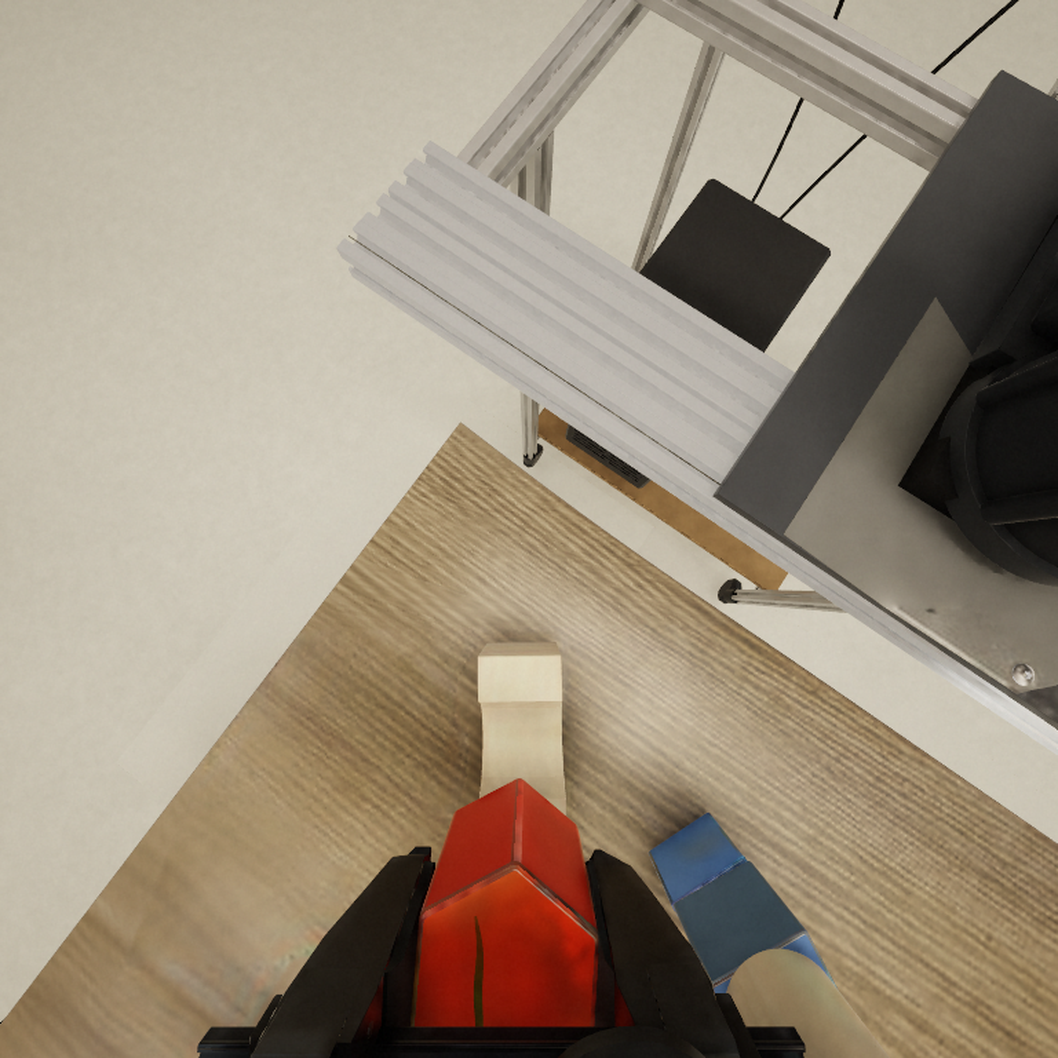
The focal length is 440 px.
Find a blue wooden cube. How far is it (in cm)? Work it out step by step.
Location: (679, 852)
Edges: (660, 881), (727, 836)
Size in pixels = sqrt((727 - 660)^2 + (881 - 836)^2) = 81 px
Actual size ≈ 2.8 cm
Depth = focal length * actual size / size in pixels = 440 * 2.8 / 81 = 15.2 cm
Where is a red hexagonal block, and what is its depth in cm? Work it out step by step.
Location: (528, 958)
Edges: (424, 902), (592, 902)
Size in pixels = 592 - 424 = 168 px
Actual size ≈ 3.6 cm
Depth = focal length * actual size / size in pixels = 440 * 3.6 / 168 = 9.4 cm
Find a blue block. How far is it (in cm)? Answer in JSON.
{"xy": [722, 938], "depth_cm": 12.1}
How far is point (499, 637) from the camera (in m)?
0.18
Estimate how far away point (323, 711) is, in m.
0.18
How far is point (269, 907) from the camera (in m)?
0.17
